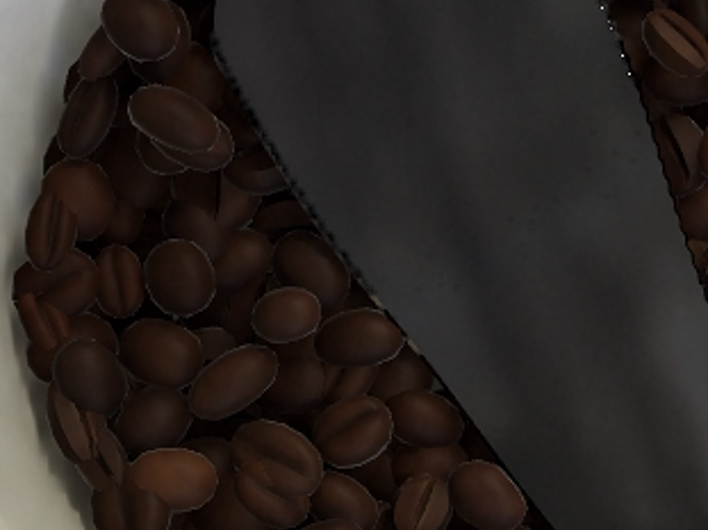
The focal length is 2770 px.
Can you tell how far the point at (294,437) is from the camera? 0.320 meters
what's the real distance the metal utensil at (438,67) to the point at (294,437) 0.047 meters
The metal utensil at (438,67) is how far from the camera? 0.329 meters
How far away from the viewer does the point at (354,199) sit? 0.326 meters
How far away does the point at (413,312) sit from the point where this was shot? 0.325 meters
